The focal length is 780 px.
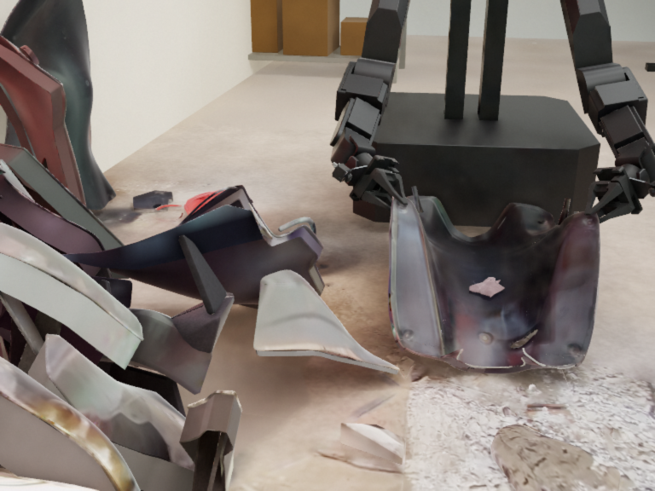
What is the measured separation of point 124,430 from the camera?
90.5 cm

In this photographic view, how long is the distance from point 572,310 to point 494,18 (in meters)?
0.945

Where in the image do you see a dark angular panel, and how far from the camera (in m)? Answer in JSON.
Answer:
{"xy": [234, 224], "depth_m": 1.226}

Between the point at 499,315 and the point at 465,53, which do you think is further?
the point at 465,53

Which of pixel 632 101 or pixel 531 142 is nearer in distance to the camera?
pixel 632 101

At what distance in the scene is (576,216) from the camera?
1481 mm

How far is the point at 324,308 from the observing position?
1319 millimetres

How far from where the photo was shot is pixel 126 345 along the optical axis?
3.390 ft

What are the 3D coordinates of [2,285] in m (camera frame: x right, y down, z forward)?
(-0.384, 0.047, 0.923)

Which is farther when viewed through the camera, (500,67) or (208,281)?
(500,67)

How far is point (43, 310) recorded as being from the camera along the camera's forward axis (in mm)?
953

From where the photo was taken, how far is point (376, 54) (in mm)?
1855

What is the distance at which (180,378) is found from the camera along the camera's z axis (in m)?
1.163

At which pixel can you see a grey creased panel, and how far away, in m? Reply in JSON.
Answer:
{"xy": [296, 301], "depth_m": 1.283}

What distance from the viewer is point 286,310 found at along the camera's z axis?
1259mm

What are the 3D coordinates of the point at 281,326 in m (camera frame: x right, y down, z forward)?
(-0.073, 0.127, 1.235)

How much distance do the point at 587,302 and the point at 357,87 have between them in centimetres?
69.0

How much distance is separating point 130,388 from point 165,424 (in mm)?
80

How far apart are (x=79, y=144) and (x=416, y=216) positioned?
39.52 inches
